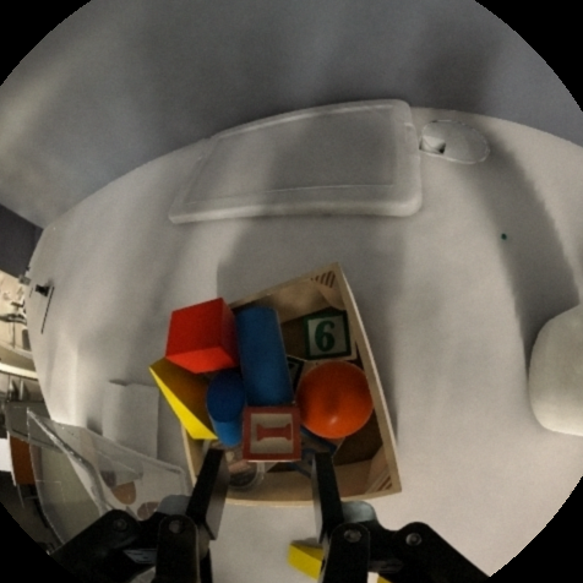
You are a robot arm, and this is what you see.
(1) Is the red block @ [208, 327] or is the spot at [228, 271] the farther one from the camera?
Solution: The spot at [228, 271].
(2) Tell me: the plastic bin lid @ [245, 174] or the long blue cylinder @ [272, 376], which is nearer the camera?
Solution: The long blue cylinder.
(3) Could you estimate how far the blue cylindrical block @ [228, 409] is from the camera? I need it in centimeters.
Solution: 11.6 centimeters.
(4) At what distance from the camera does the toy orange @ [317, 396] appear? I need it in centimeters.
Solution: 12.2 centimeters.
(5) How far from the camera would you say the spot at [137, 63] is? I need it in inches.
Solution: 8.3 inches.
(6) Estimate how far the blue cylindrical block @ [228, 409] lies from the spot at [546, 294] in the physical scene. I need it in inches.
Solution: 10.0 inches.
